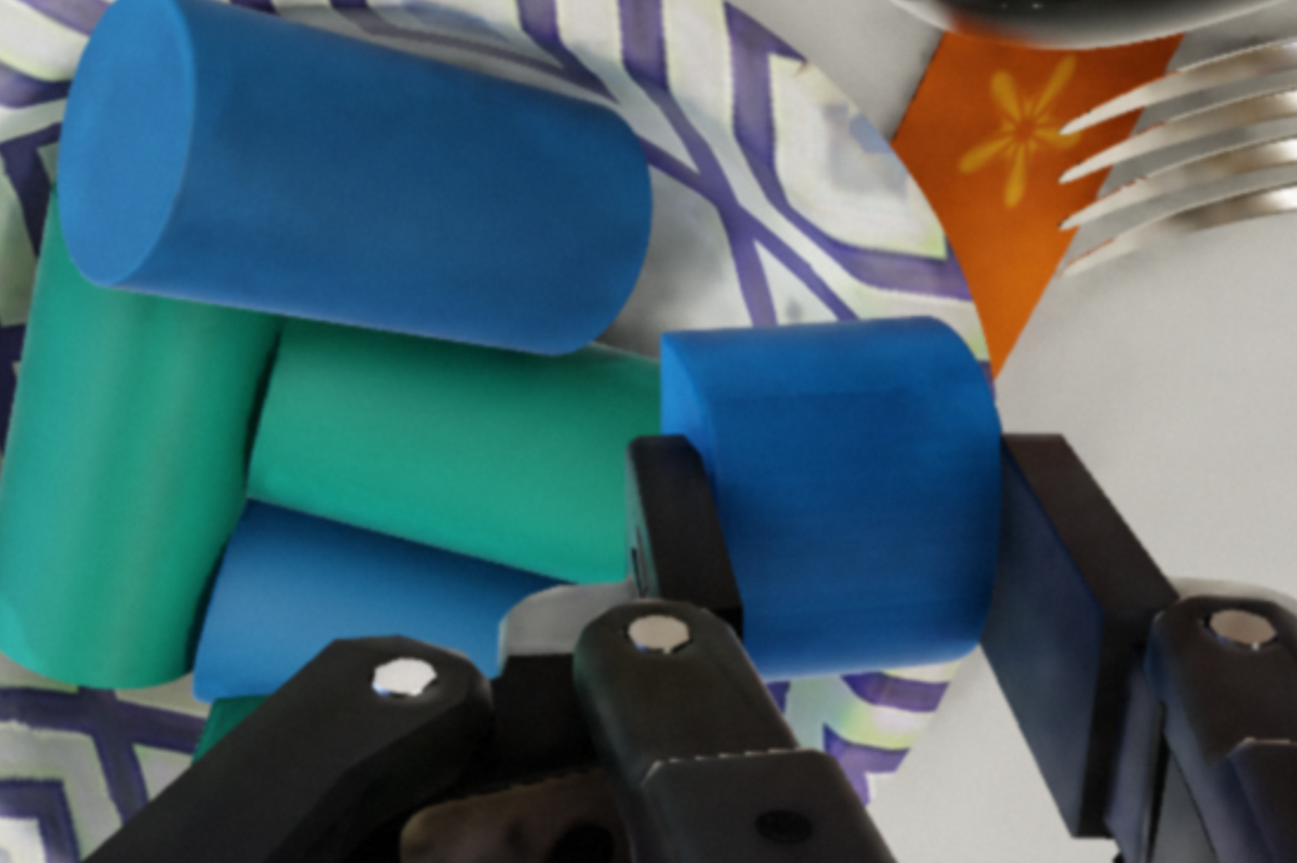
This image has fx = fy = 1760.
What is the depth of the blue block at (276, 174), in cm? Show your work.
Actual span ≈ 6.5 cm
Edge pixels: (64, 117), (640, 273)
Apparent span = √((640 − 64)² + (273 − 117)²) = 597 px
Depth = focal length × actual span ÷ apparent span = 1760 × 6.5 ÷ 597 = 19.2 cm
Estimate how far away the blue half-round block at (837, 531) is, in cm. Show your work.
Actual span ≈ 3.5 cm
Edge pixels: (824, 320), (846, 673)
Apparent span = √((846 − 824)² + (673 − 320)²) = 354 px
Depth = focal length × actual span ÷ apparent span = 1760 × 3.5 ÷ 354 = 17.4 cm
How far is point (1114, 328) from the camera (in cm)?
24.2
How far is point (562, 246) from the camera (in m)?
0.195
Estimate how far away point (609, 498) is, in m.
0.215
